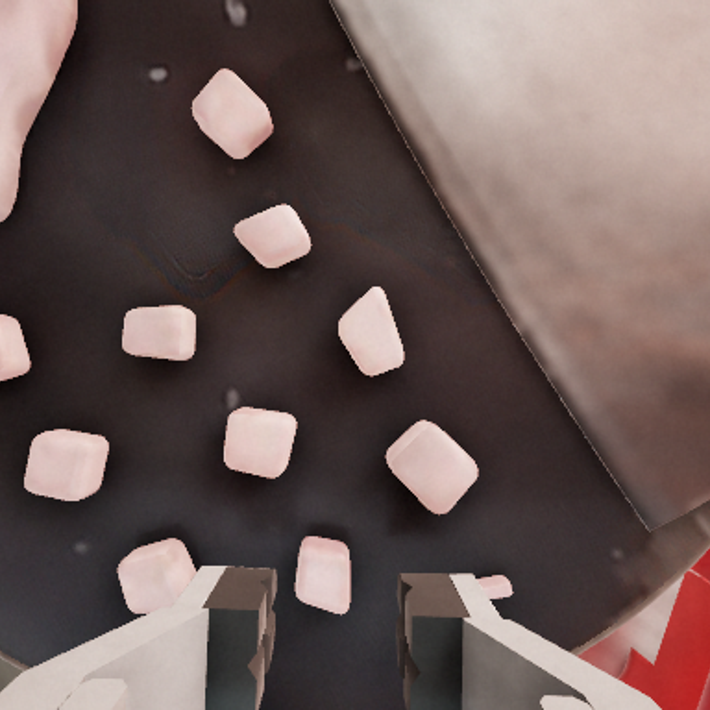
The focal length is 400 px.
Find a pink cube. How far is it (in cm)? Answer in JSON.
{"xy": [320, 559], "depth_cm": 9.9}
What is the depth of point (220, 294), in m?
0.11
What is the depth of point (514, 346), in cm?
11.1
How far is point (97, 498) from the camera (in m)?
0.11
